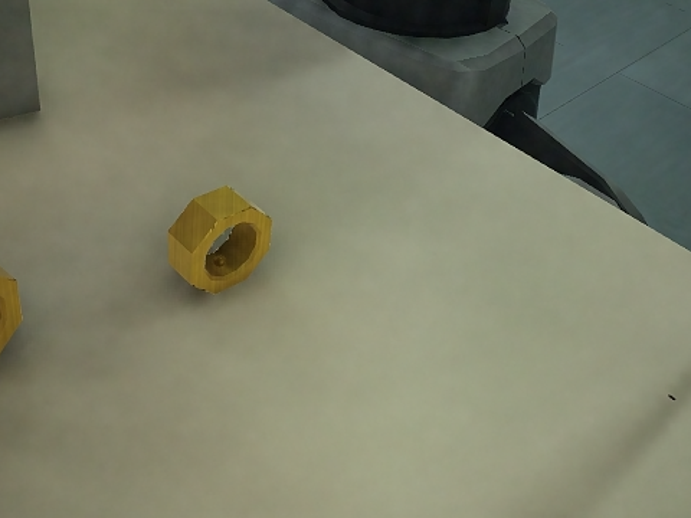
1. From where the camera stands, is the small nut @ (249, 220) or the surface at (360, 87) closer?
the small nut @ (249, 220)
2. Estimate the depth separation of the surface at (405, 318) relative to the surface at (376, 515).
4.3 centimeters
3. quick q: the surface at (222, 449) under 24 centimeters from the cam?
yep
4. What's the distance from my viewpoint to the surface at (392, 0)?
38.6 centimeters
